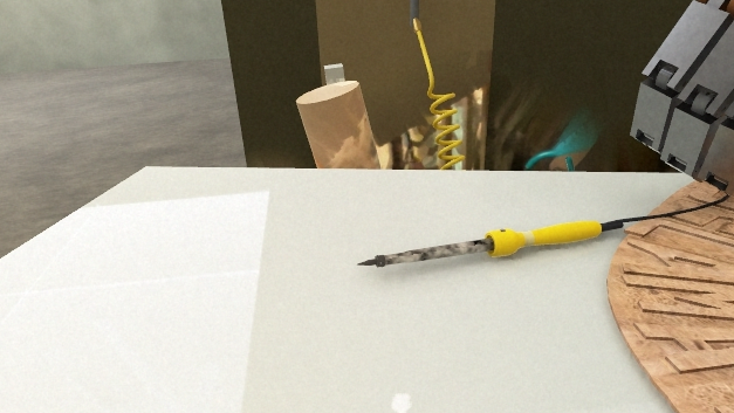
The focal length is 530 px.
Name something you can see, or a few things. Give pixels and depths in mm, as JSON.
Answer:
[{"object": "yellow coiled air hose", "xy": [455, 158], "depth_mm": 1335}, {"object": "yellow wood-burning pen", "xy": [551, 234], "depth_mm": 463}]

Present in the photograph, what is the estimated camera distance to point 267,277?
44.2 centimetres

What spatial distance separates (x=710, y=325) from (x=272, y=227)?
37.2 centimetres

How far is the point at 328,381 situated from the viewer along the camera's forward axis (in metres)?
0.325

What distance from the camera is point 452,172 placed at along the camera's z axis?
0.649 meters

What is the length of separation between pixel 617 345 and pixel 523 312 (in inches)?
2.52

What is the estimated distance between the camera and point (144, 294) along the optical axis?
42.7 cm

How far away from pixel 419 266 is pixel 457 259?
0.034 metres

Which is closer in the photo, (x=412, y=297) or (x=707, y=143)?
(x=412, y=297)

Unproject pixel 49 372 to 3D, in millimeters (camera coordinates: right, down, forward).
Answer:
(-210, 110, 343)

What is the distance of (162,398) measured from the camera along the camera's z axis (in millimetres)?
317

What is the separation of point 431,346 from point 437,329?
20mm

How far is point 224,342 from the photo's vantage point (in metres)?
0.365

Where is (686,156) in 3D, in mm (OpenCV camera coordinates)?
(277, -42, 473)

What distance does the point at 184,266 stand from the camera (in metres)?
0.467

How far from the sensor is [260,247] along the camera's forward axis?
0.493 meters

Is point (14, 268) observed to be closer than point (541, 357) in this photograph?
No

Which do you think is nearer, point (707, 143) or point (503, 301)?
point (503, 301)
